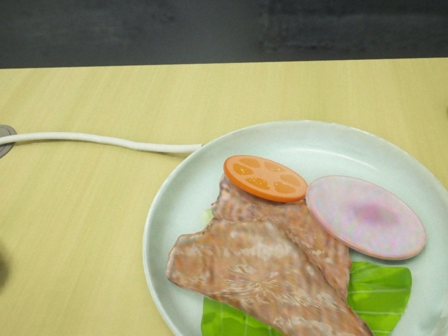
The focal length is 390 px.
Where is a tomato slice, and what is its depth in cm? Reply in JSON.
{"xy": [281, 188], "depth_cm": 28.7}
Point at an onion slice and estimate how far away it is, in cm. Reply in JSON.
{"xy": [344, 207], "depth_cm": 27.7}
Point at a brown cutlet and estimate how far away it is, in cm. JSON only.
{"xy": [275, 289], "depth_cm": 23.1}
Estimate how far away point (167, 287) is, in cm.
26.1
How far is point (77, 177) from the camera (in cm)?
35.6
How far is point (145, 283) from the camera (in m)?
0.276
